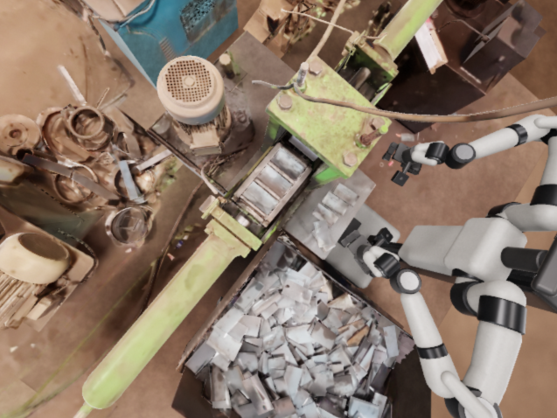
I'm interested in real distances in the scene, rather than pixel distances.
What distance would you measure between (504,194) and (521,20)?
1360mm

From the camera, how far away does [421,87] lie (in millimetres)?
1601

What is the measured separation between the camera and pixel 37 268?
2.996 feet

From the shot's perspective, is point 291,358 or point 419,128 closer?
point 291,358

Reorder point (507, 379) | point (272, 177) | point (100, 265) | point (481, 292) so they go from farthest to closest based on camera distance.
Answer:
point (100, 265)
point (272, 177)
point (481, 292)
point (507, 379)

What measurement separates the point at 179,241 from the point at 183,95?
3.776 feet

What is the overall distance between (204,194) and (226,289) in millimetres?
666

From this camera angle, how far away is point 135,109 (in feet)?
5.613

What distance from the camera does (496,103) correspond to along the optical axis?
84.37 inches

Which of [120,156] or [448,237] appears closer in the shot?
[448,237]

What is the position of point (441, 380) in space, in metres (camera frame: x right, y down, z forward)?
(0.362, 0.382, 0.590)

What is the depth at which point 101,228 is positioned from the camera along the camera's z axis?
1.646 metres

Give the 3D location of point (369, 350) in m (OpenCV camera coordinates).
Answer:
(0.363, 0.563, 1.051)

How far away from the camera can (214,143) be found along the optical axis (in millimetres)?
943

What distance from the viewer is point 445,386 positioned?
1.920ft

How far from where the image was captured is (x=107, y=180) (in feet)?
5.460

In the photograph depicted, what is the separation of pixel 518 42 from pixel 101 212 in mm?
2520
